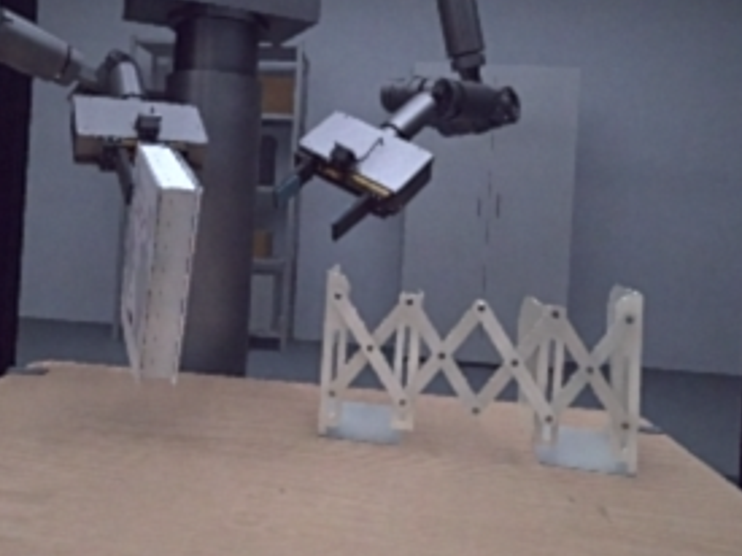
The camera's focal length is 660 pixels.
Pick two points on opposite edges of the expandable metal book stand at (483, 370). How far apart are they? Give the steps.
Real span: about 30.4 cm
Opposite edges: (321, 360), (639, 381)
Span in pixels = sqrt((639 - 321)^2 + (381 - 360)^2) = 319 px
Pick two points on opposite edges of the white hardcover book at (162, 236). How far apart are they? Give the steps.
Real span: about 24.1 cm
Opposite edges: (148, 377), (171, 146)
Span in pixels = sqrt((171 - 148)^2 + (377 - 146)^2) = 232 px
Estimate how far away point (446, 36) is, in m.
1.147
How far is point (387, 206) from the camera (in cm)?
78.0
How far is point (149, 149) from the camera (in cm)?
70.2
